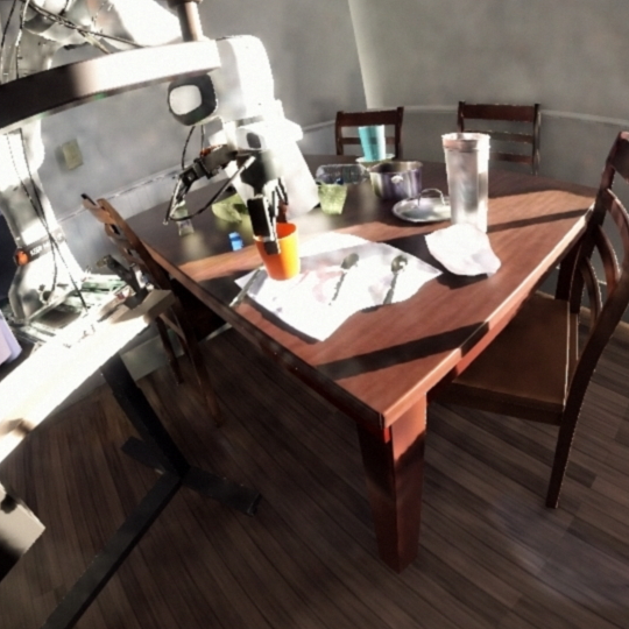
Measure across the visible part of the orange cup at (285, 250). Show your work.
Actual size ≈ 6.5 cm
Endpoints: (262, 260), (298, 245)
Size in the image = sqrt((298 - 262)^2 + (260 - 245)^2) = 39 px
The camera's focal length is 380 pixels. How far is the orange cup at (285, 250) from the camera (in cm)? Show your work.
Distance = focal length * actual size / size in the image = 380 * 6.5 / 39 = 63.3 cm
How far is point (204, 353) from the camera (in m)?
1.840
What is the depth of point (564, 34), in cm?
104.7
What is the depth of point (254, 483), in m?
1.151
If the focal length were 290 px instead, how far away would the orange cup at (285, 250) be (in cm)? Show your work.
Distance = focal length * actual size / size in the image = 290 * 6.5 / 39 = 48.3 cm
